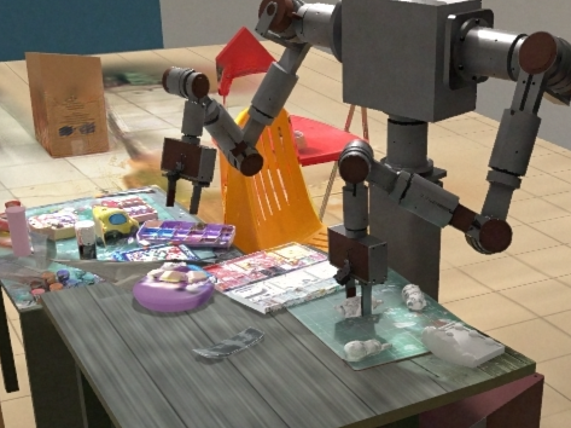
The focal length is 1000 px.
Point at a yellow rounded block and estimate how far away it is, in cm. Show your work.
Position in the image: (110, 230)
Edges: (115, 207), (115, 243)
Size in pixels = 243 − 207 = 36 px
Real size ≈ 10.8 cm
Depth = focal length × real size / size in pixels = 1000 × 10.8 / 36 = 300.0 cm
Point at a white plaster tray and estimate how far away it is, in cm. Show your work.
Position in the image: (476, 352)
Edges: (424, 328), (489, 359)
Size in pixels = √((489 − 424)² + (359 − 328)²) = 72 px
Real size ≈ 14.5 cm
Depth = focal length × real size / size in pixels = 1000 × 14.5 / 72 = 201.4 cm
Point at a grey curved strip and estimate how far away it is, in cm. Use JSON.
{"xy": [229, 347], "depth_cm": 198.5}
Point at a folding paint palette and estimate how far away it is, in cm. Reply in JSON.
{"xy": [292, 278], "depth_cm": 228.0}
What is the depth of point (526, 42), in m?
2.09
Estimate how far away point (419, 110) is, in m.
2.30
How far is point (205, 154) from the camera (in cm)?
242.7
